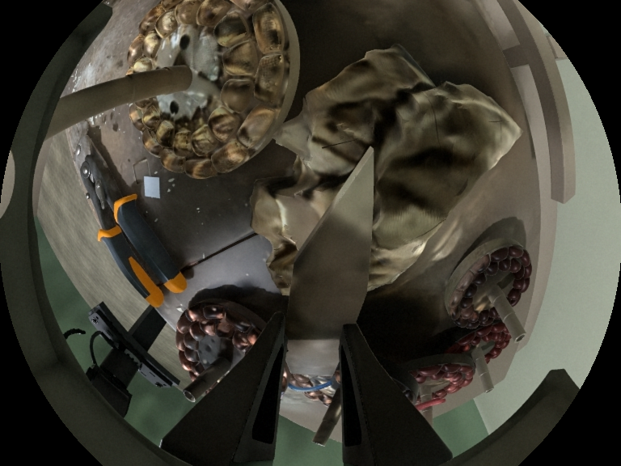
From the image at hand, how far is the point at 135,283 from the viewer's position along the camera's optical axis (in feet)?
0.574

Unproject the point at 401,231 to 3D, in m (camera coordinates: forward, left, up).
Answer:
(0.111, -0.050, 0.001)

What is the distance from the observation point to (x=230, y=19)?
0.205 ft

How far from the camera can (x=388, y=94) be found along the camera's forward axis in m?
0.099

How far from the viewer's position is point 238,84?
0.285ft

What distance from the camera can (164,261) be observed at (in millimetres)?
173

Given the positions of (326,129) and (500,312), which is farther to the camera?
(500,312)

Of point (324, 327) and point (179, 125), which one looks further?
point (179, 125)

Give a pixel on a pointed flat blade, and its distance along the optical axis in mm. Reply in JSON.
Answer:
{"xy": [315, 311], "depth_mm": 79}

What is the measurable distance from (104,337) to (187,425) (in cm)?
39.3

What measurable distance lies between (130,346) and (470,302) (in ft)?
1.643

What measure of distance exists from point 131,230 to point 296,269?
18.6cm

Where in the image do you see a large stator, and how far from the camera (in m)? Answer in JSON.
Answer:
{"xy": [242, 72], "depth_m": 0.083}

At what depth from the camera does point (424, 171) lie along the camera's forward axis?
0.331ft

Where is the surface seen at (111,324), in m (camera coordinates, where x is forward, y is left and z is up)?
(0.227, 0.334, -0.153)

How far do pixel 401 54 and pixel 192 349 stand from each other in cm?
31.7

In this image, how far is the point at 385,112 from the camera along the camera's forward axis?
10.3 cm

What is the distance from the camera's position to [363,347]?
6.9 cm

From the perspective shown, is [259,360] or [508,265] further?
[508,265]
